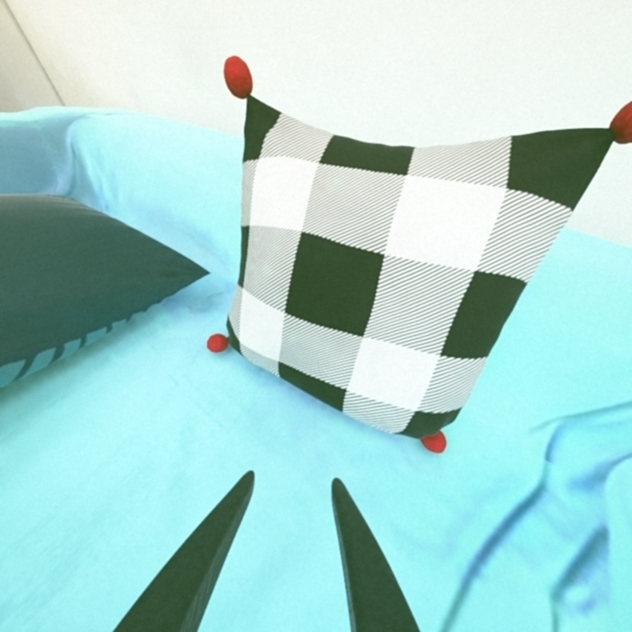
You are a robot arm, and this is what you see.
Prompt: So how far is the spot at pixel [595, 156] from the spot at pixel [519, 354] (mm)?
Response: 227 millimetres

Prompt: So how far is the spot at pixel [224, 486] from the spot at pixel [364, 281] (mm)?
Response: 275 millimetres

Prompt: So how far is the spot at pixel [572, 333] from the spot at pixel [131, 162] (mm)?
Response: 905 millimetres

